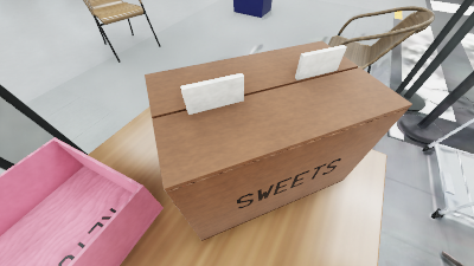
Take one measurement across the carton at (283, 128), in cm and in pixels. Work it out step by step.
Actual span ≈ 15.1 cm
Opposite edges: (269, 50), (297, 199)
Span in pixels = √((297 - 269)² + (199 - 50)²) = 152 px
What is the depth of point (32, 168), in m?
0.187
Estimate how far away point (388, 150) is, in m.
1.395
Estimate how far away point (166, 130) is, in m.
0.119
